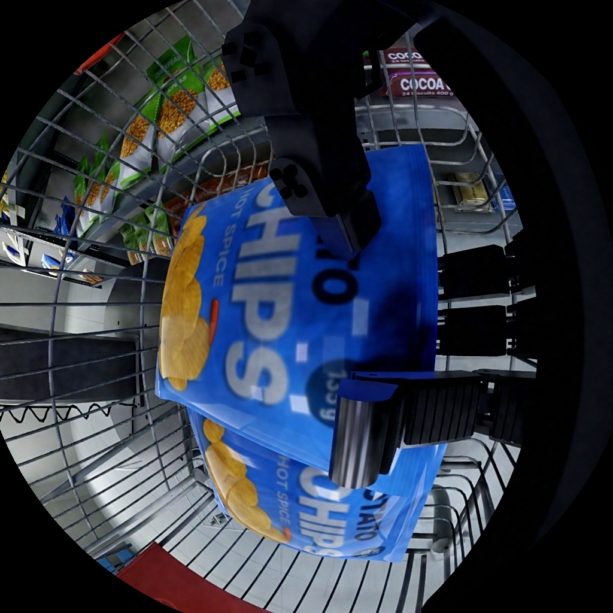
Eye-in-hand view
Need to know the nearer one: the shopping cart at pixel (197,475) or the surface at (128,415). the shopping cart at pixel (197,475)
How far back from the lens is the surface at (288,205)? Report lengths in cm. 7.4 centimetres
Does the surface at (216,112) appear deeper in the image than the surface at (273,306)? Yes or no? yes
depth from camera for the surface at (346,509)
Report lengths in cm. 10.7 centimetres
In this picture, how far from the camera is the surface at (291,206)? Report lengths in cm. 7.3 centimetres
